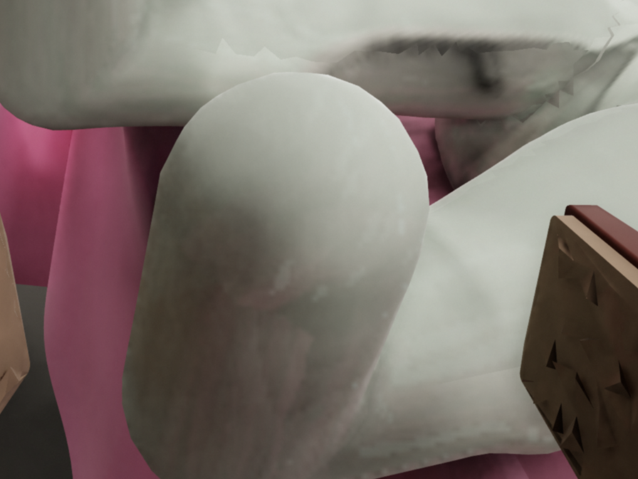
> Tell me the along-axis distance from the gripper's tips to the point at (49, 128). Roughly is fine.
0.07 m
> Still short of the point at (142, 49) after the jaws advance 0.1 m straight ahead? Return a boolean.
False
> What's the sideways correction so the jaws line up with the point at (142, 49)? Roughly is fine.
Left: 0.03 m
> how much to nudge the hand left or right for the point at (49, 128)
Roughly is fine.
Left: 0.05 m
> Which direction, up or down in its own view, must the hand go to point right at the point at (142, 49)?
Up
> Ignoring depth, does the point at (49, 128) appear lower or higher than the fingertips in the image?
Higher
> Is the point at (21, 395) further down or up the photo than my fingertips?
Down
